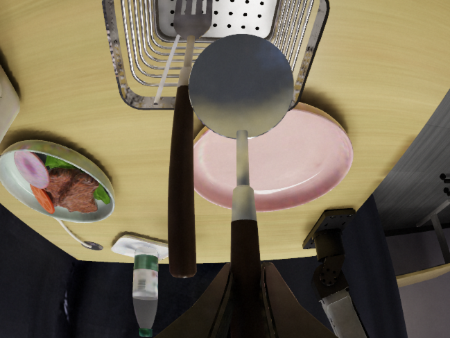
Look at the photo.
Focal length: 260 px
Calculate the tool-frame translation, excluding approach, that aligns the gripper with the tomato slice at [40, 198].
0.356 m to the left, 0.087 m down
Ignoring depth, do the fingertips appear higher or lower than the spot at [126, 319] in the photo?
Higher
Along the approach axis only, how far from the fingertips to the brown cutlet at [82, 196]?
0.222 m
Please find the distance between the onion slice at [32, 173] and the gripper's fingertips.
0.380 m
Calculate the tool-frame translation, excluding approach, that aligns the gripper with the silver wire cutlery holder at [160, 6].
0.065 m to the left, 0.131 m up
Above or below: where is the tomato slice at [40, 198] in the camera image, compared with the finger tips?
Above
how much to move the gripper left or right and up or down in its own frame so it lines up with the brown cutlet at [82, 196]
0.248 m to the left, 0.076 m down
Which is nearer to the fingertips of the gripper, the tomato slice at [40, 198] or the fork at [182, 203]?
The fork
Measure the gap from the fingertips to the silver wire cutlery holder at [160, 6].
0.193 m
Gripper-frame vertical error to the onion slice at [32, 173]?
0.029 m down
